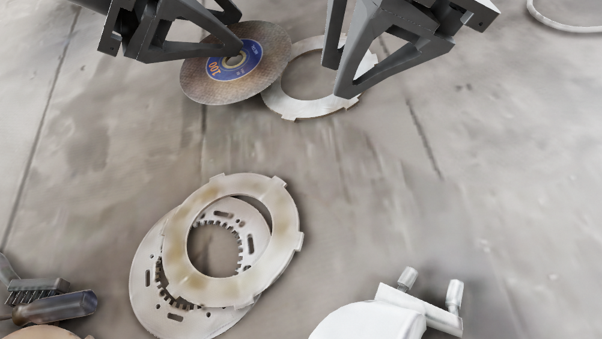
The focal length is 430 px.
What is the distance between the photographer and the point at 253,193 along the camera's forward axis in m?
0.29

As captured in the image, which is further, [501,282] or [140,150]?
[140,150]

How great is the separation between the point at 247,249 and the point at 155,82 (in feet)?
0.71

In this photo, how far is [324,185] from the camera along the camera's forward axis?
0.29m

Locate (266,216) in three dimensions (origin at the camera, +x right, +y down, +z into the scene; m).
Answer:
(-0.023, 0.032, 0.286)

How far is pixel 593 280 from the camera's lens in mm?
213

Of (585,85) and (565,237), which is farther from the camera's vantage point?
(585,85)

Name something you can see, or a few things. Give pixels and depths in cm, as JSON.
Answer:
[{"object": "grinding disc", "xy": [247, 82], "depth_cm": 33.6}, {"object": "white charging cable", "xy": [561, 26], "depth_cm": 31.0}, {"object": "friction ring", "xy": [220, 291], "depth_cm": 25.7}, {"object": "screwdriver", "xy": [44, 314], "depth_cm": 26.9}, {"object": "silver cover", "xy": [394, 317], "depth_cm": 18.1}]

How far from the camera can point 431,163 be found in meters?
0.28

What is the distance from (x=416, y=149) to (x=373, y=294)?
103 millimetres

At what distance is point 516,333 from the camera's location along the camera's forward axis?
0.21 meters

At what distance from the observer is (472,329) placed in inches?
8.46

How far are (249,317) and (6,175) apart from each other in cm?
28.2

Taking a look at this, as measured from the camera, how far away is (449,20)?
250 millimetres

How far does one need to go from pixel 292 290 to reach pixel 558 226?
0.15 meters

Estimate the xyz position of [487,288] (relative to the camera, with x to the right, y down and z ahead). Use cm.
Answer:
(9.8, 6.3, 22.4)

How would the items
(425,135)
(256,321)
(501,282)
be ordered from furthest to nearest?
(425,135)
(256,321)
(501,282)

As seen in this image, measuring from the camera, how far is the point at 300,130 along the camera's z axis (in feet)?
1.06
